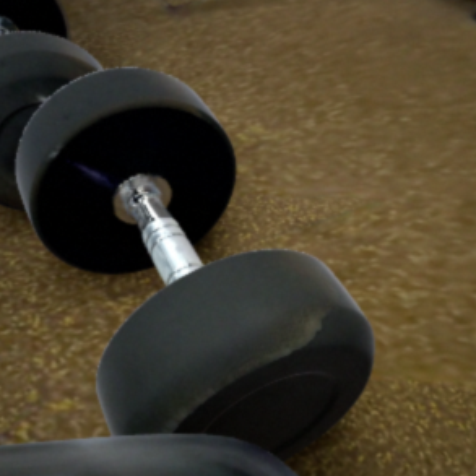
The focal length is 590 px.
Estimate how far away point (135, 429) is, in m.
0.300
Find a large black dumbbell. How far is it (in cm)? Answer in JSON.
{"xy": [111, 153], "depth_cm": 41.7}
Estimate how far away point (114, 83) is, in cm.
40.9
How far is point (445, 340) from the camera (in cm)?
50.5
